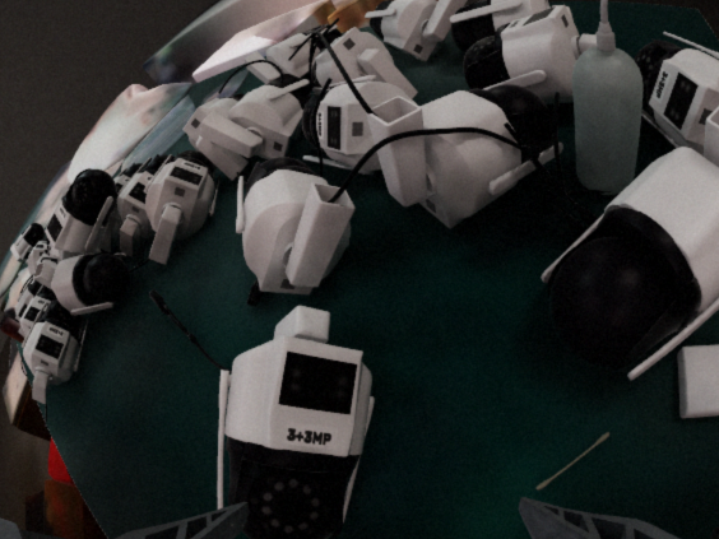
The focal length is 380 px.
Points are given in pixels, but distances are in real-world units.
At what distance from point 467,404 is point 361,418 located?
0.303 ft

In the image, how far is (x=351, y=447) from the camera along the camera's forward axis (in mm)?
255

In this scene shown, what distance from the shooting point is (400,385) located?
33.2cm

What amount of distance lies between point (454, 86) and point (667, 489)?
0.594 m

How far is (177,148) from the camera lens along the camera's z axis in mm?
946

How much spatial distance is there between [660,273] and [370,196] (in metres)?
0.357

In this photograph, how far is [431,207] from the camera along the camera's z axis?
0.391 meters

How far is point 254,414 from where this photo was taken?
0.242 metres

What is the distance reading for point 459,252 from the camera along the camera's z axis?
380 millimetres

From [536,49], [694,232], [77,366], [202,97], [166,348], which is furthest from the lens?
[202,97]

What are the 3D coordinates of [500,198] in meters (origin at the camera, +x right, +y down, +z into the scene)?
(0.155, -0.079, 0.394)

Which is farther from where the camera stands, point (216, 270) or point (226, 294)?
point (216, 270)

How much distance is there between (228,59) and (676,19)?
1587 mm

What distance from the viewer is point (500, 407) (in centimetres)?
28.3

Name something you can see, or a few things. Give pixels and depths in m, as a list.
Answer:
- white sponge block (710, 388): 0.190 m
- squeeze bottle (615, 135): 0.269 m

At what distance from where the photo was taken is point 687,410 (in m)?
0.193

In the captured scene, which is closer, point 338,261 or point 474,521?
point 474,521

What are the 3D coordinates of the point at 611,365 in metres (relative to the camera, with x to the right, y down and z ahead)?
(0.170, 0.066, 0.212)
